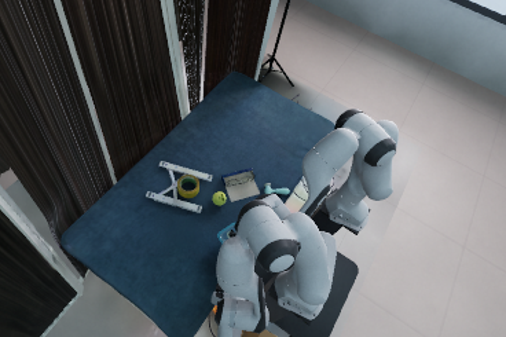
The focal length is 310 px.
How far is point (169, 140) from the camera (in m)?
1.68
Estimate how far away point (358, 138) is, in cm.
97.6
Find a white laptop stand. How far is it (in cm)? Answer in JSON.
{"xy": [197, 174], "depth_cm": 157.9}
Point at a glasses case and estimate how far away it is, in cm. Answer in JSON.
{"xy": [237, 190], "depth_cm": 157.6}
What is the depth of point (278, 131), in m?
1.80
